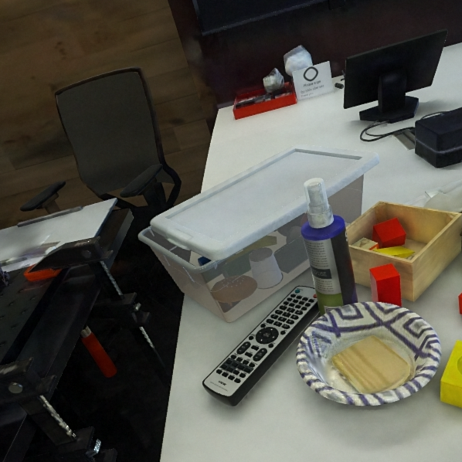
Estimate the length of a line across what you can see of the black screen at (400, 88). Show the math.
True span: about 19.3 cm
Edges: (388, 44), (409, 118)
Span in the image = sqrt((409 - 388)^2 + (118 - 44)^2) = 77 px
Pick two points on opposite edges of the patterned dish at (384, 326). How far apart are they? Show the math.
True span: about 14.9 cm
Edges: (296, 353), (441, 353)
Span in the image = 441 - 296 = 145 px
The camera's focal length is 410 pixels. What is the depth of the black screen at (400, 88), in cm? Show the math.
Depth = focal length * true span / span in the image = 410 * 19.3 / 77 = 102.8 cm
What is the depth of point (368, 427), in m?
0.41
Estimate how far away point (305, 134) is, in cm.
124.1
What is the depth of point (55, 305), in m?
0.46
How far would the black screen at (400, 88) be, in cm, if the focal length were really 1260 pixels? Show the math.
Depth = focal length * true span / span in the image = 1260 * 19.3 / 77 = 315.8 cm
